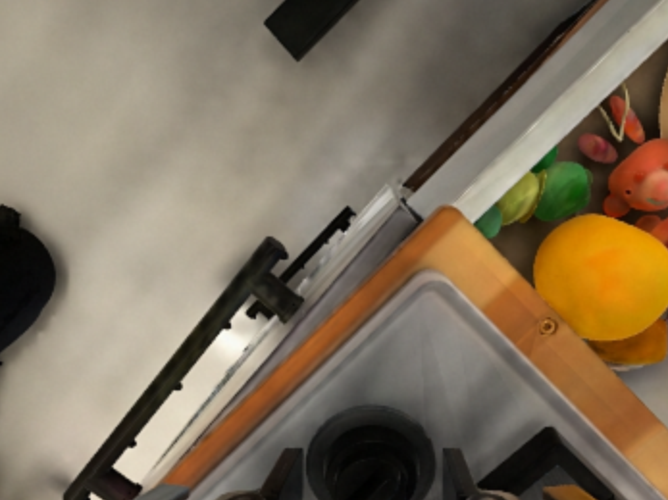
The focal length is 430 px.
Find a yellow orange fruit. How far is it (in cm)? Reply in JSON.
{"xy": [611, 302], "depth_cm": 18.7}
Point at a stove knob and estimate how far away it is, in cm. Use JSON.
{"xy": [376, 483], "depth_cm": 14.3}
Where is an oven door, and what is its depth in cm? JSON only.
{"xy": [106, 481], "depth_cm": 25.1}
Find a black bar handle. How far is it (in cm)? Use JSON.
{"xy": [293, 272], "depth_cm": 57.2}
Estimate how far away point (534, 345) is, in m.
0.170
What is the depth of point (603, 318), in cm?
19.2
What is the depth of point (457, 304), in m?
0.151
